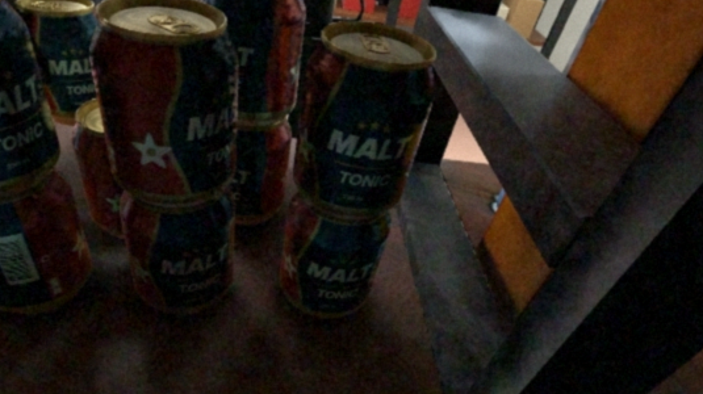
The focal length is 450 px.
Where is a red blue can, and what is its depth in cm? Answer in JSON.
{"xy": [337, 250], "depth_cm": 25.6}
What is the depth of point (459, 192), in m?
0.462
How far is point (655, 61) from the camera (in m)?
0.230
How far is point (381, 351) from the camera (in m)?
0.300
